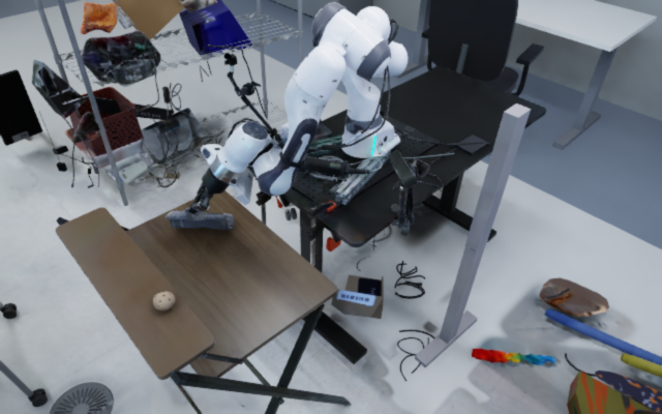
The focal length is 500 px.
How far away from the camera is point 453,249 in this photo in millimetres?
2576

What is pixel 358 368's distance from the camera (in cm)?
204.4

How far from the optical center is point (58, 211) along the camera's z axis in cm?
273.6

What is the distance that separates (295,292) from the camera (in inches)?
56.67

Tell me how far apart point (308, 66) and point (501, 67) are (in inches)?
71.44

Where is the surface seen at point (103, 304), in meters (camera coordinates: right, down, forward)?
(-1.029, 0.443, 2.263)

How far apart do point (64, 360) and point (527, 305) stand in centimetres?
202.2

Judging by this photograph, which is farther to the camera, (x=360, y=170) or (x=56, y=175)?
(x=56, y=175)

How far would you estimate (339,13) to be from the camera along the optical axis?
1.225 metres

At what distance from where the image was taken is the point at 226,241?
1586mm

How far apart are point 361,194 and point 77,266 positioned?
1.574m

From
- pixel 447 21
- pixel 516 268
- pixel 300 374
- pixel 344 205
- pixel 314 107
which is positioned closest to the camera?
pixel 314 107

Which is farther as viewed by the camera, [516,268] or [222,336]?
[516,268]

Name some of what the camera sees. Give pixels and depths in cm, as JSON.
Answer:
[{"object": "grey towel", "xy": [227, 220], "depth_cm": 155.2}, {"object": "chair", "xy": [37, 402], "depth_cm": 187.1}]

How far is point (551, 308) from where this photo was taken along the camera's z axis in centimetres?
229.9

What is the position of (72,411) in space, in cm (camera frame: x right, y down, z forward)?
(-97.3, 77.0, 188.2)

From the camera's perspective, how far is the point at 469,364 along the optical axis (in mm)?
2069

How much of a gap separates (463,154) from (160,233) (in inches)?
43.98
